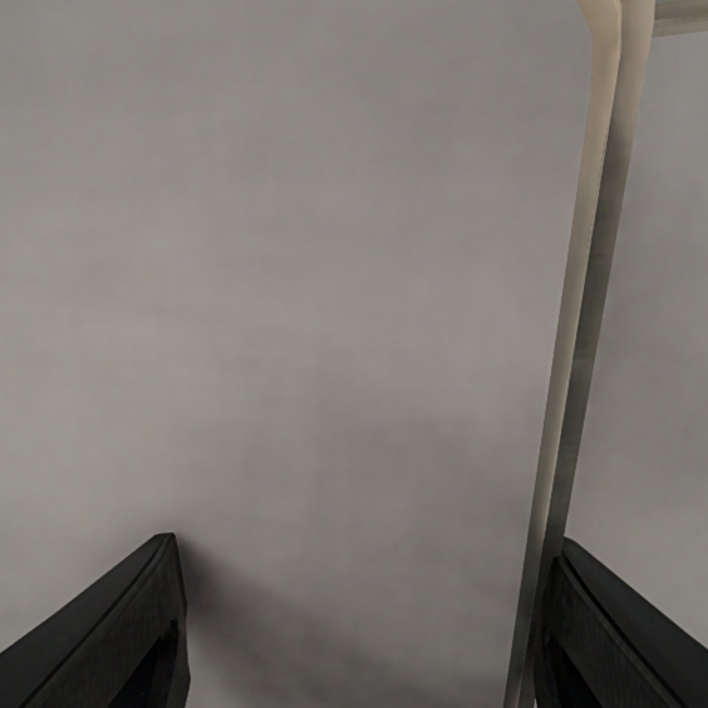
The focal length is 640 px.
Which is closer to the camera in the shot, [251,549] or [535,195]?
[535,195]

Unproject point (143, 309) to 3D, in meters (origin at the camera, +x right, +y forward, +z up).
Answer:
(-0.026, 0.079, 0.006)

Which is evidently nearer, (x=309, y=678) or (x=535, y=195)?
(x=535, y=195)

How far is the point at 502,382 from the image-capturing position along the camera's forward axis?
0.070m

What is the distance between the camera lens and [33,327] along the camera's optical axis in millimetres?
85

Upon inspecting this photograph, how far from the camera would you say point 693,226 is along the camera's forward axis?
12.4 centimetres

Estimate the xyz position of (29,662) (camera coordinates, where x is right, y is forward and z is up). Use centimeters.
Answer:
(-3.2, 6.2, -3.0)

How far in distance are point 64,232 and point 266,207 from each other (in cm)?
2.7

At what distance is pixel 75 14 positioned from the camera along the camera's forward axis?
0.065m

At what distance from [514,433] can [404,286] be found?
0.068ft

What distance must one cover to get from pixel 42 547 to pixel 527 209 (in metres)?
0.093

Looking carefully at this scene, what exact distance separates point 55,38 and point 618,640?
0.086 meters

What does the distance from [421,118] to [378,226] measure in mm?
11

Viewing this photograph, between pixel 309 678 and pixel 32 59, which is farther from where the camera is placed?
pixel 309 678

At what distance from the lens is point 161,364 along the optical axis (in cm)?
8.2

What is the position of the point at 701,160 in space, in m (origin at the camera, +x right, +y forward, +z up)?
(0.063, 0.119, 0.035)

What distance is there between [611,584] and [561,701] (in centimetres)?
2.0

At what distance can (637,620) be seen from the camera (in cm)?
7.1

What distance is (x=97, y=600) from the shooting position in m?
0.074

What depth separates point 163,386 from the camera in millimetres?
83

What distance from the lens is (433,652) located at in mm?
90
